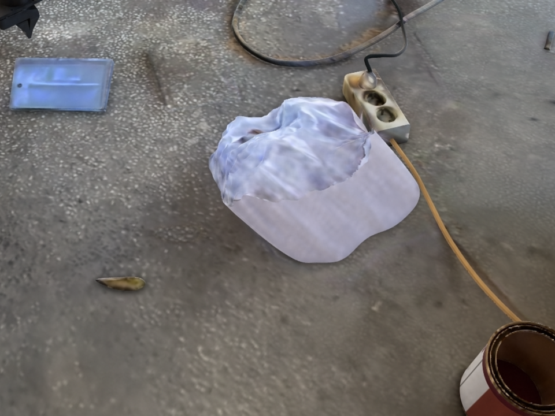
distance from camera to the small dry leaf seen at 114,285 ... 841 mm
estimated depth of the translucent plastic case seen at 68,81 ... 1053 mm
the spot at 13,193 distance to camera ... 945 mm
proximity winner the spot at 197,240 vs the hose seen at 312,63 ... the spot at 197,240
